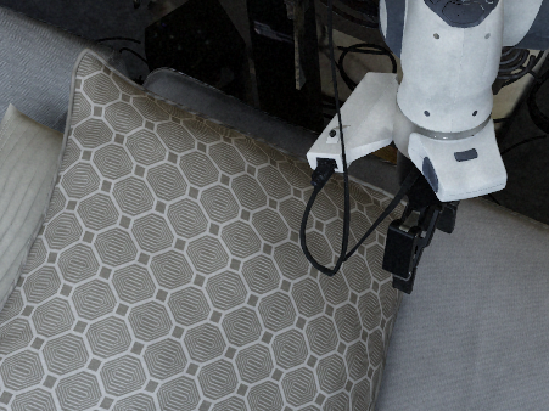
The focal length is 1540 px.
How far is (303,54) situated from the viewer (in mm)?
1865

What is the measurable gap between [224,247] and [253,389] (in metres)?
0.158

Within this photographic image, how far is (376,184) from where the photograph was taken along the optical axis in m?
1.953

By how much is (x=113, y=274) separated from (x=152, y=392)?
5.21 inches

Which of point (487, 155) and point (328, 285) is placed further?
point (328, 285)

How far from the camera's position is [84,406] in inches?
62.12

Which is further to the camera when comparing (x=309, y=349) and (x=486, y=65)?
(x=309, y=349)

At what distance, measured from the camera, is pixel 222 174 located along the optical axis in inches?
67.67

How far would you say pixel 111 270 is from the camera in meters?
1.625

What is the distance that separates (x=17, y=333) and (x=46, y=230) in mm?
125

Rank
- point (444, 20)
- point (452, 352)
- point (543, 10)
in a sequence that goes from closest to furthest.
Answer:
point (444, 20)
point (543, 10)
point (452, 352)

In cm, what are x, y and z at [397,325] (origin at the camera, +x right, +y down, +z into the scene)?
(14.7, 14.4, 183.4)

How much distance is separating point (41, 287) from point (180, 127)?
255 mm

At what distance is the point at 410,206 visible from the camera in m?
1.461

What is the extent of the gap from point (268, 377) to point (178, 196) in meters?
0.221

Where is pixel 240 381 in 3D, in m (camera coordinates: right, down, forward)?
(-0.036, 0.188, 1.638)

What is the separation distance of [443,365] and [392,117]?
453 millimetres

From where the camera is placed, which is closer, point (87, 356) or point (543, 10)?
point (543, 10)

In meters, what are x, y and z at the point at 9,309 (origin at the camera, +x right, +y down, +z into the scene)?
(-0.281, 0.110, 1.625)

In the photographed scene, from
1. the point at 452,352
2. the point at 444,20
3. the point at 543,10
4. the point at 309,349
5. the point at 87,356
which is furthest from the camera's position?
the point at 452,352

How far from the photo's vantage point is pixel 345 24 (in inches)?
96.32

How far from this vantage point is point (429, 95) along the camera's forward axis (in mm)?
1350

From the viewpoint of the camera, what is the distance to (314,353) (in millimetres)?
1693
